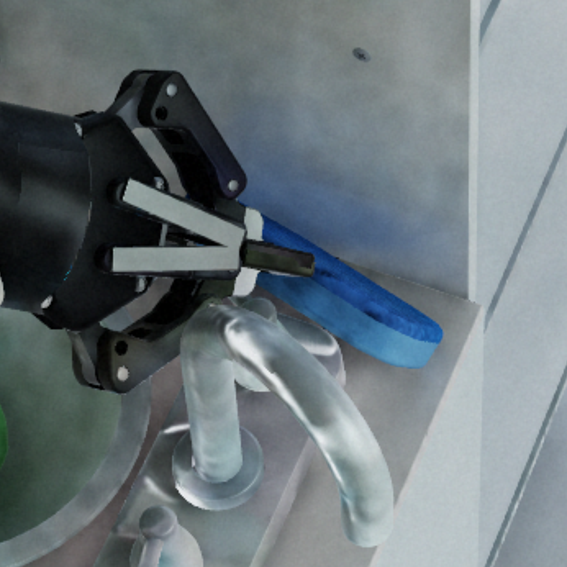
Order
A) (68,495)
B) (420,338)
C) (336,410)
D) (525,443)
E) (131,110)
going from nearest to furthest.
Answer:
1. (336,410)
2. (131,110)
3. (420,338)
4. (68,495)
5. (525,443)

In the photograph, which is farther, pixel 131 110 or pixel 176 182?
pixel 176 182

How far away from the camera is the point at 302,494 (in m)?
1.03

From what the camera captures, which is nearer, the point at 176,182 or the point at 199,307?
the point at 199,307

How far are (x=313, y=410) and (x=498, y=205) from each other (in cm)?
27.1

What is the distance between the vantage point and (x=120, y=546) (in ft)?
3.30

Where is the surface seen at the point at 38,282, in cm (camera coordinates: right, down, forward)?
(-8.9, 0.0, 91.8)

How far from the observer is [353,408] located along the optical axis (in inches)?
34.63

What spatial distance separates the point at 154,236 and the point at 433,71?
0.12m

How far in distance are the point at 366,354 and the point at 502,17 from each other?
0.16m

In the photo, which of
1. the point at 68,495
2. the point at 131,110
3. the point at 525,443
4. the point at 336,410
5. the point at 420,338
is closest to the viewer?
the point at 336,410

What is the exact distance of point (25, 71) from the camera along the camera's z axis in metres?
1.07

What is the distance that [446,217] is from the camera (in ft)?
3.38

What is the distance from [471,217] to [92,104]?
0.17 meters

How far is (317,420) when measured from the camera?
2.869 ft

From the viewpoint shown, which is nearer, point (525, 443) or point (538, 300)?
point (538, 300)

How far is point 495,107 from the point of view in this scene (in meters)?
1.04

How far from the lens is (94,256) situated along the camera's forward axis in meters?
0.95

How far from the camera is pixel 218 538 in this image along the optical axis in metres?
1.01

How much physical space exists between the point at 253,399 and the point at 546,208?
0.27 metres

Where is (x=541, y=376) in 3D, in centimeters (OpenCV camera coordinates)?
(14.5, 5.2, 140.8)

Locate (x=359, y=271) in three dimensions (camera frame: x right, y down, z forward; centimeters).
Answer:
(3.3, -0.5, 108.8)

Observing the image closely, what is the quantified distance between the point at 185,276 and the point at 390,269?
143mm
